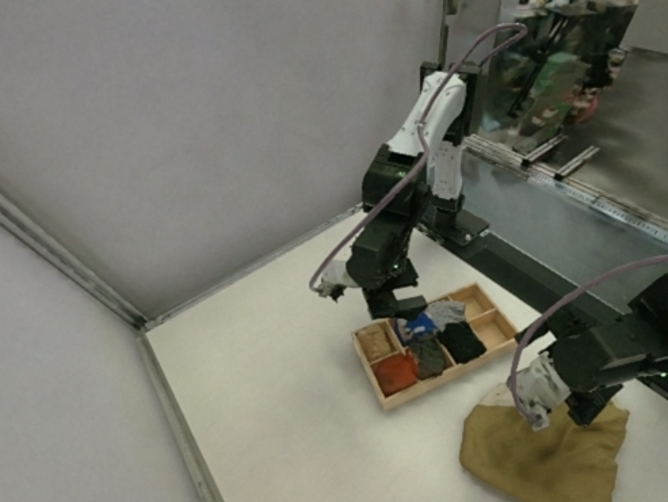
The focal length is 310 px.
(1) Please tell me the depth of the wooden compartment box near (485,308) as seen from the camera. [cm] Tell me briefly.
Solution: Somewhere near 64.1 centimeters.
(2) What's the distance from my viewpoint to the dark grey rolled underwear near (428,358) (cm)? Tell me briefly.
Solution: About 54.0 centimeters from the camera.
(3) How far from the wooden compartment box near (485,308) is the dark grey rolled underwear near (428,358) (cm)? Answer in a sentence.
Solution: My estimate is 21.0 centimeters.
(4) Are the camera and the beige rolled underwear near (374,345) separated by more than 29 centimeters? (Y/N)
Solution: Y
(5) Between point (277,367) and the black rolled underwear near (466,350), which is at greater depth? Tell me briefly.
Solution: Point (277,367).
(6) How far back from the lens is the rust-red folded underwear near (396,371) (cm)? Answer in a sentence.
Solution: The depth is 54.1 centimeters.
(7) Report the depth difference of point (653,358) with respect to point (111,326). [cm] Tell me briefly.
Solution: -52.7 centimeters, approximately.
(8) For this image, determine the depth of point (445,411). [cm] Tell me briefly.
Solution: Roughly 52.3 centimeters.
